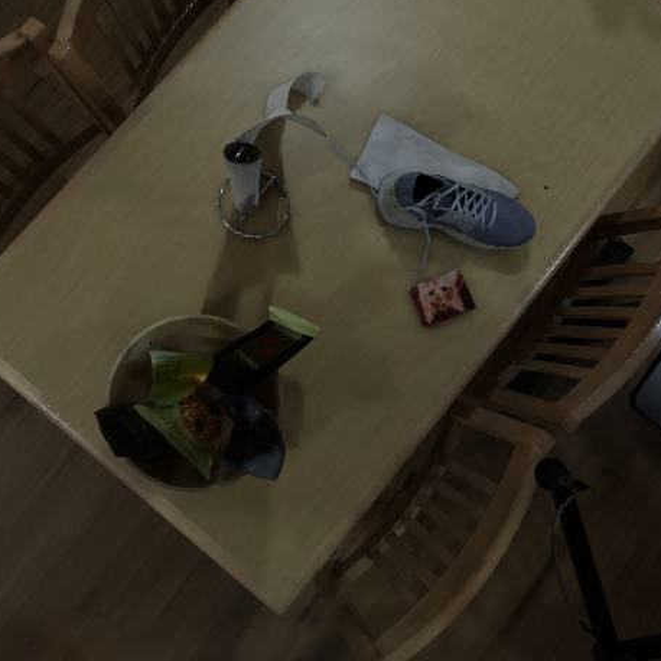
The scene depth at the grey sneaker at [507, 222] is 3.9 ft.
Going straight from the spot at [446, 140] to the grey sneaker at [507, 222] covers 0.6 ft.
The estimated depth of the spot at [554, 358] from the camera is 6.7 ft.
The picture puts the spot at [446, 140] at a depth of 4.1 ft.
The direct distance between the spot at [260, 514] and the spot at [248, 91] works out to 2.4 ft.
